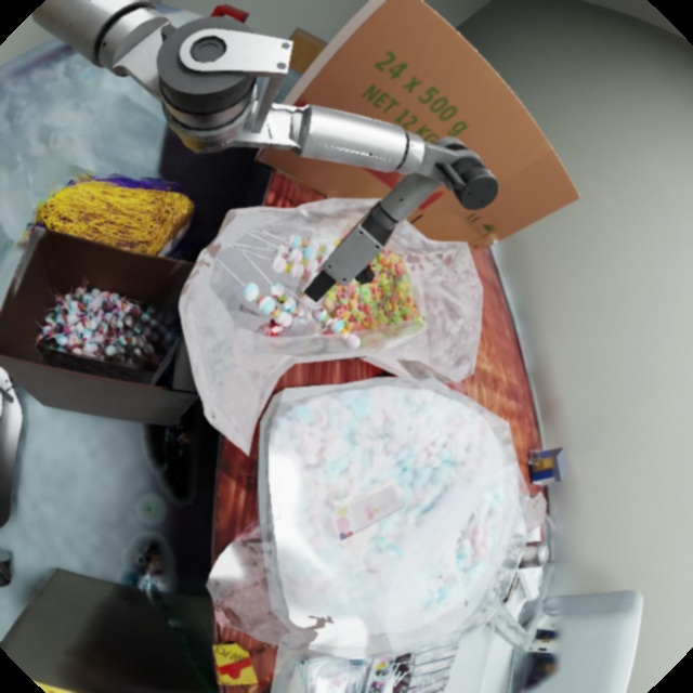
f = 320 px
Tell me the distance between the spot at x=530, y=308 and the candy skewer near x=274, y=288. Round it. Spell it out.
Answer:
One hundred twenty-seven centimetres.
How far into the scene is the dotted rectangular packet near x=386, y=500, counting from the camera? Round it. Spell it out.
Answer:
Forty-five centimetres.
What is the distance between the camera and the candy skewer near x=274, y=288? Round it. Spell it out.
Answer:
Fifty-four centimetres.
